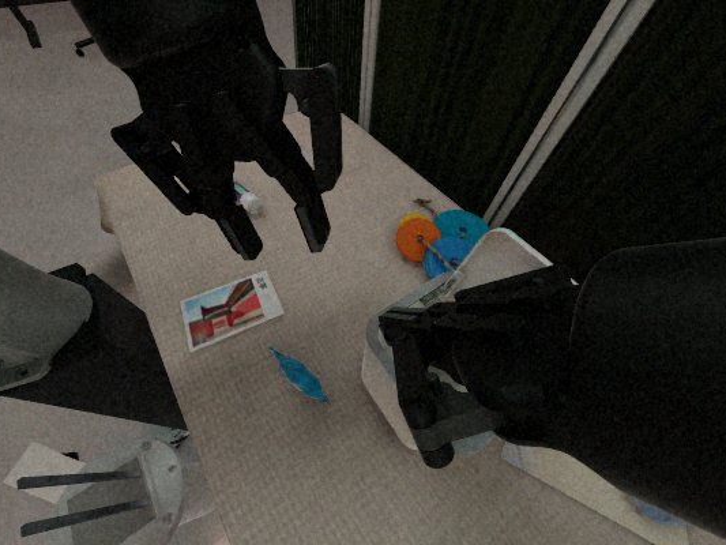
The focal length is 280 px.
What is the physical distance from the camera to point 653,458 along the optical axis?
64 mm

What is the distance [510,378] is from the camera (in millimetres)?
93

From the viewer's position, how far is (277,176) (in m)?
0.163

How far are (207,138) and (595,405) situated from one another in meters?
0.198

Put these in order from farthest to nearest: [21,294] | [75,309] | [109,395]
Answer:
[109,395]
[75,309]
[21,294]

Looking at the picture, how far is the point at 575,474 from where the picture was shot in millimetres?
363

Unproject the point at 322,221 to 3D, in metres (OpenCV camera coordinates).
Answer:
(-0.028, -0.034, 0.187)

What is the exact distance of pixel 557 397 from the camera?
8.1 cm

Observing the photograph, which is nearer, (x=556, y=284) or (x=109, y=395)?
(x=556, y=284)

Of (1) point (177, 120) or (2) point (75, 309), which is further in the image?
(2) point (75, 309)

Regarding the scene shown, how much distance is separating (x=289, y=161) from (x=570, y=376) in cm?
15.9

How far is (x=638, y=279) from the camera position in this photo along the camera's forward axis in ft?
0.241

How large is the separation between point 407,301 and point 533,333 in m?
0.186

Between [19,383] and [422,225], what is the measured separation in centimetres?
63.3

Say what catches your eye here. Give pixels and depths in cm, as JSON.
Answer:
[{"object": "orange disc", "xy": [403, 240], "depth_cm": 52.0}]

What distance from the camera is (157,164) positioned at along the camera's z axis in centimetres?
16.8

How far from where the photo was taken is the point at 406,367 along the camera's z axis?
121 mm

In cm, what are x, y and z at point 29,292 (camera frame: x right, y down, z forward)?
(-42.3, 2.5, 34.1)
